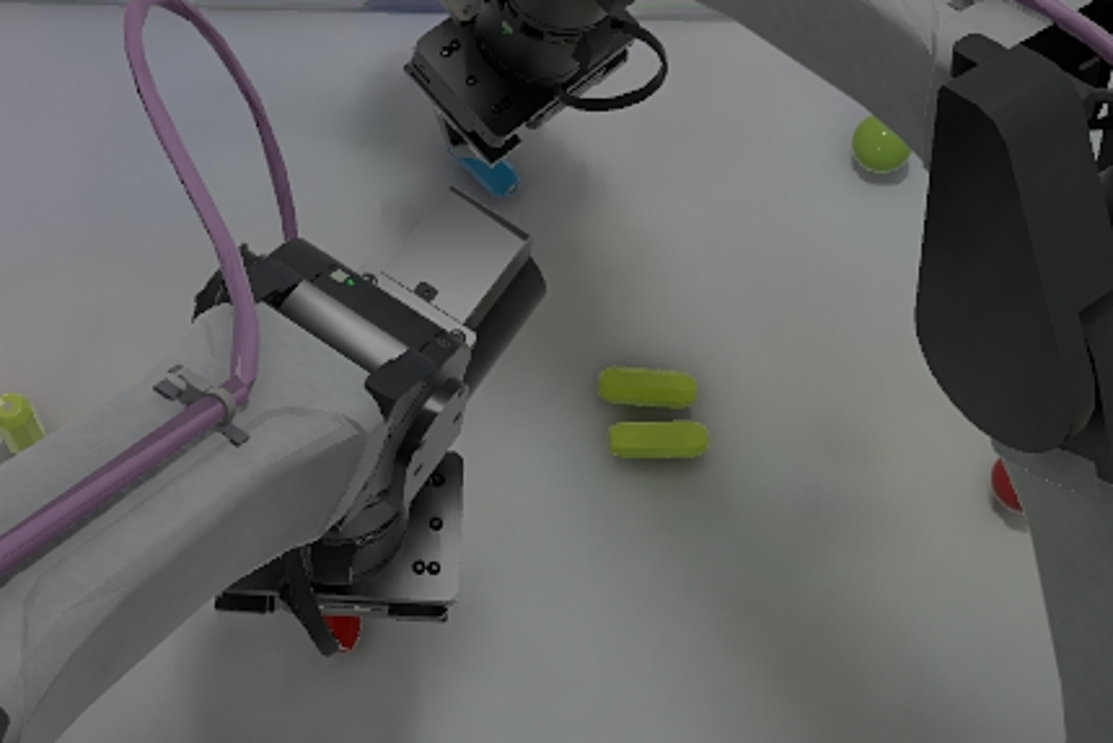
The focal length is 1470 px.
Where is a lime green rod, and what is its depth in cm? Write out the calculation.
Pixel: (630, 381)
Edge pixels: (598, 383), (696, 391)
Apparent span = √((696 − 598)² + (391 − 383)²) = 98 px
Real span ≈ 5.3 cm
Distance = focal length × real span ÷ apparent span = 1470 × 5.3 ÷ 98 = 79.5 cm
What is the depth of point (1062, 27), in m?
0.43
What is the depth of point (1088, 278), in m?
0.42
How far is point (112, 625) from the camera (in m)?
0.32
